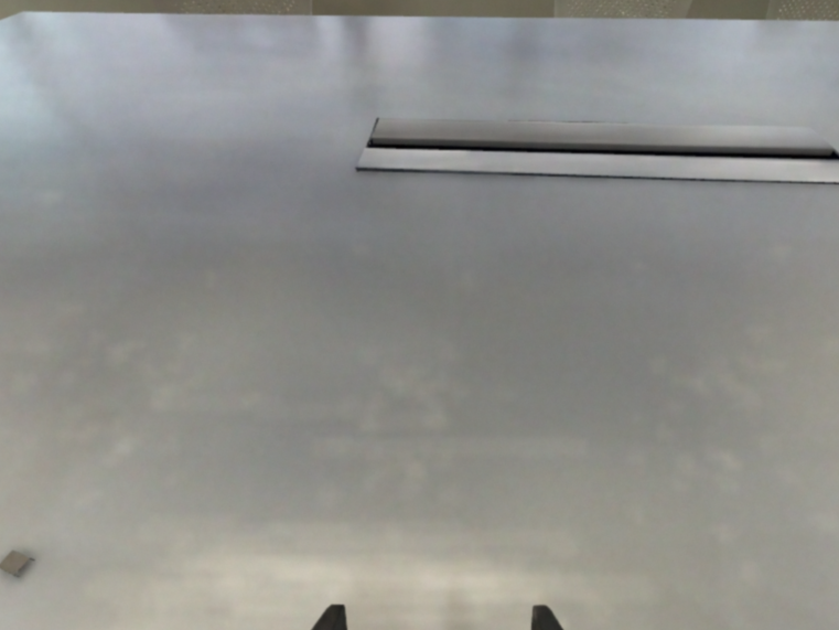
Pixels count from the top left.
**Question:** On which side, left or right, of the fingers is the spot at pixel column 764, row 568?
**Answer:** Relative to my fingers, the spot at pixel column 764, row 568 is on my right.

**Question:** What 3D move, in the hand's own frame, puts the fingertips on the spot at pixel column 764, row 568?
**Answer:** The hand-frame displacement from the fingertips to the spot at pixel column 764, row 568 is 172 millimeters right, 112 millimeters down and 114 millimeters forward.

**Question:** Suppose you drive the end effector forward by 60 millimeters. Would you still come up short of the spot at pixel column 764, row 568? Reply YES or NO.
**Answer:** YES.

